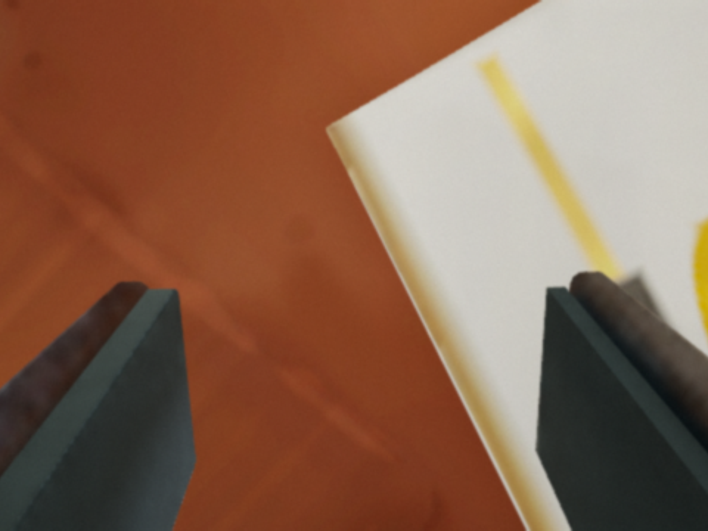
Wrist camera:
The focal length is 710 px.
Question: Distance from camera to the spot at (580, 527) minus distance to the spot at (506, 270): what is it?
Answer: -44 mm

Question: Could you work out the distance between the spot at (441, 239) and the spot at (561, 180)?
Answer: 20 mm

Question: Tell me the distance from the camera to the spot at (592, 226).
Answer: 107 mm

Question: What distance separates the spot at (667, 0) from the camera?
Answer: 107 mm

